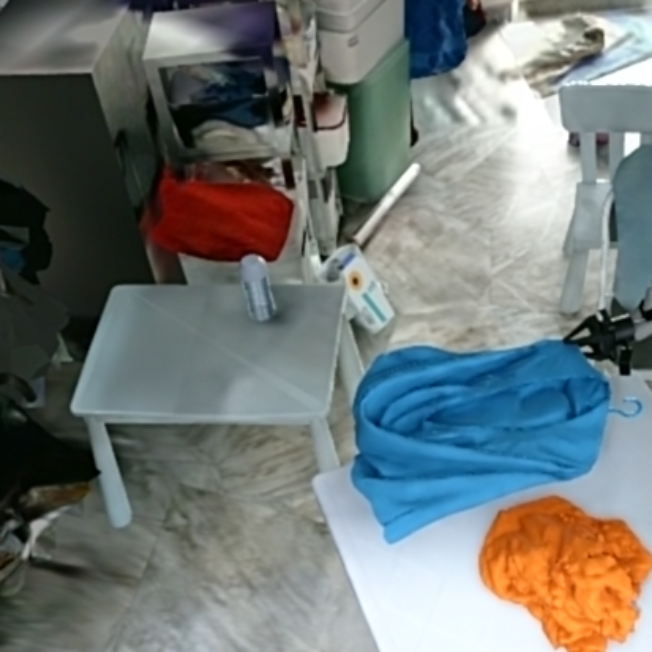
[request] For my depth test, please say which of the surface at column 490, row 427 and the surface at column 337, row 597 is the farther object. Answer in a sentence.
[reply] Of the two, the surface at column 490, row 427 and the surface at column 337, row 597, the farther is the surface at column 337, row 597.
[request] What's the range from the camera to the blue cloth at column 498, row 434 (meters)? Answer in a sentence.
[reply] From the viewpoint of this photo, the blue cloth at column 498, row 434 is 2.30 meters away.
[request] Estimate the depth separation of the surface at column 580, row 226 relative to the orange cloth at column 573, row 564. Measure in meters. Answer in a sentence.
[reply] The camera's distance to the surface at column 580, row 226 is greater than its distance to the orange cloth at column 573, row 564 by 1.53 meters.
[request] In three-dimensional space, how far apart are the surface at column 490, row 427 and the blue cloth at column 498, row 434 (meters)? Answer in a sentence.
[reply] In the real scene, the surface at column 490, row 427 and the blue cloth at column 498, row 434 are separated by 0.04 meters, point to point.
